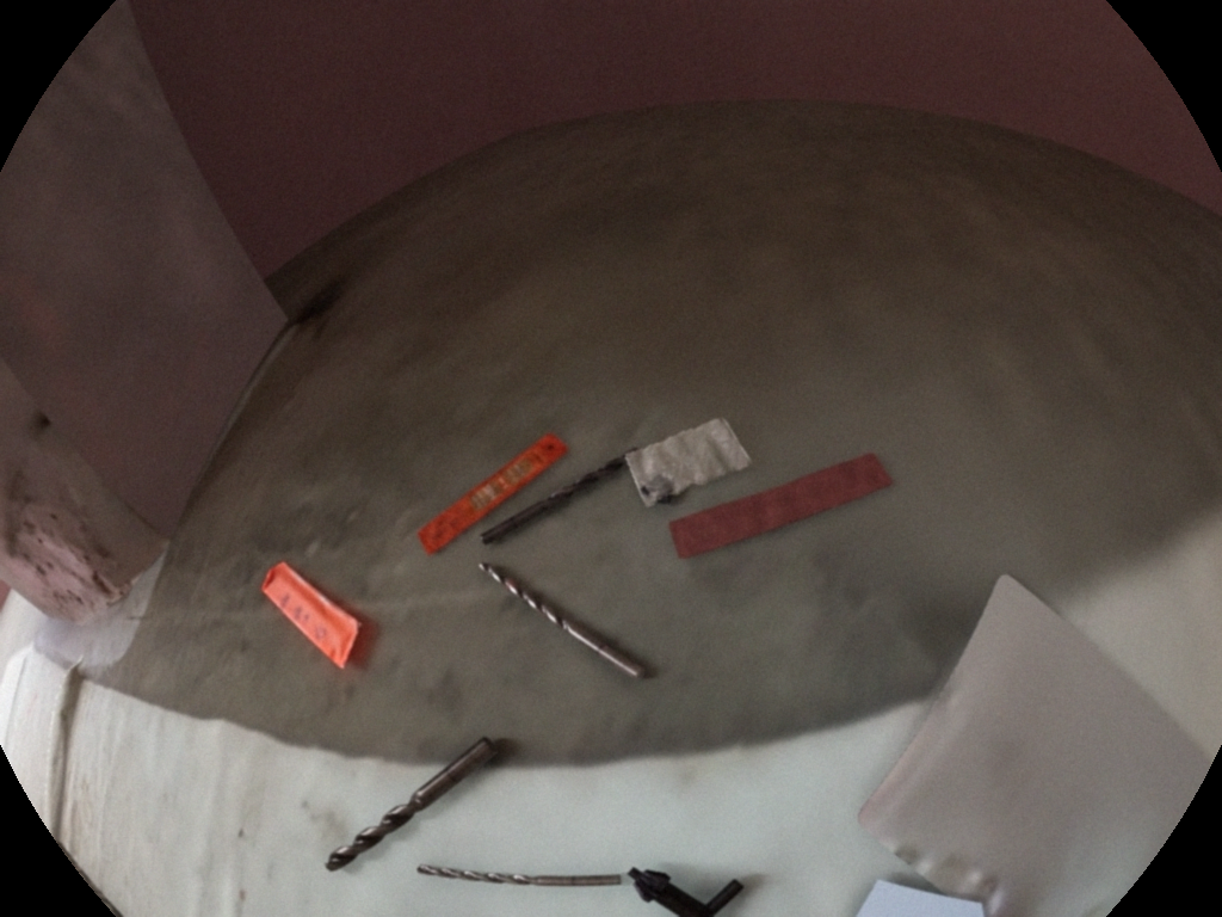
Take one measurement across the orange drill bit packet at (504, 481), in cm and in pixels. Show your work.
Actual size ≈ 10.6 cm
Endpoints: (422, 544), (560, 440)
Apparent size = sqrt((560 - 422)^2 + (544 - 440)^2) = 173 px
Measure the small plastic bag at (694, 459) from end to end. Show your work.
Actual size ≈ 5.9 cm
Endpoints: (636, 483), (738, 442)
Apparent size = sqrt((738 - 636)^2 + (483 - 442)^2) = 110 px
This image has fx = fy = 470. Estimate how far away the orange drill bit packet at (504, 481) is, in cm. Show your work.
Depth = focal length * actual size / apparent size = 470 * 10.6 / 173 = 28.8 cm
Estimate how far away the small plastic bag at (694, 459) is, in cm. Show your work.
Depth = focal length * actual size / apparent size = 470 * 5.9 / 110 = 25.2 cm
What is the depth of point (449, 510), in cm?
27.3
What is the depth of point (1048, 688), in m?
0.117
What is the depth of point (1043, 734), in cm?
10.6
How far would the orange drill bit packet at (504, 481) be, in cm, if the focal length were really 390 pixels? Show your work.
Depth = focal length * actual size / apparent size = 390 * 10.6 / 173 = 23.9 cm
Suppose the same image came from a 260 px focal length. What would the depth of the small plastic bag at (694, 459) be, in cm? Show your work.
Depth = focal length * actual size / apparent size = 260 * 5.9 / 110 = 13.9 cm
